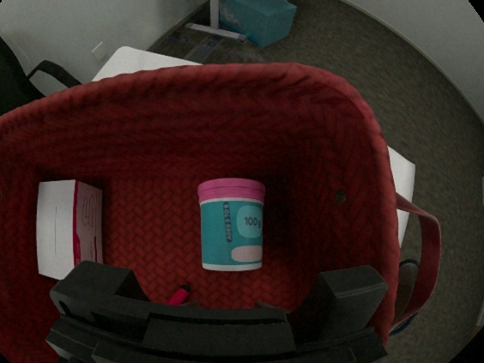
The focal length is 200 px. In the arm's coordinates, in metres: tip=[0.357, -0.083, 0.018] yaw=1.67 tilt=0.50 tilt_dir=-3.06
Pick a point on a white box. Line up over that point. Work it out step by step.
White box: at (57, 235)
Where the gripper would land: (226, 277)
Offset right in the image ≈ -0.205 m
Offset up in the image ≈ 0.037 m
Image right, in the arm's axes = (cos(yaw), sin(yaw)) = (cos(1.67), sin(1.67)) = (-0.099, 0.995)
Image up, in the arm's axes = (-sin(yaw), cos(yaw)) = (-0.995, -0.099)
Move = offset right * image right + offset up * image up = -0.205 * (-0.099, 0.995) + 0.037 * (-0.995, -0.099) = (-0.017, -0.208) m
New position = tip + move = (0.357, -0.083) + (-0.017, -0.208) = (0.340, -0.291) m
Distance to move = sqrt((-0.017)^2 + (-0.208)^2) = 0.209 m
Lined up before moving (within 0.02 m)? 0.209 >= 0.02, so no
